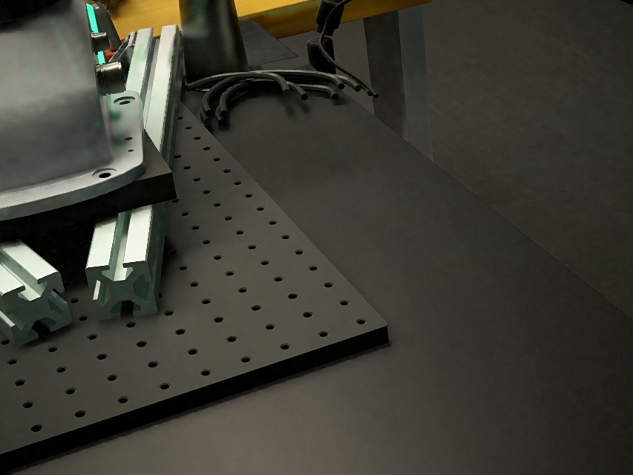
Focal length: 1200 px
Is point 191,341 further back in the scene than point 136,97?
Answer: No.
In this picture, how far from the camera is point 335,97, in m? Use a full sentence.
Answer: Point 335,97 appears at a camera distance of 1.073 m.
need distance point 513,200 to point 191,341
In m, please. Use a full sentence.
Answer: Measured point to point, point 513,200 and point 191,341 are 1.779 m apart.
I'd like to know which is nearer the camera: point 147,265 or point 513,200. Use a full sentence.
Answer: Comparing point 147,265 with point 513,200, the nearer to the camera is point 147,265.
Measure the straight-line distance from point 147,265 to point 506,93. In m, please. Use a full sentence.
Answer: The 3D distance between point 147,265 and point 506,93 comes to 2.285 m.
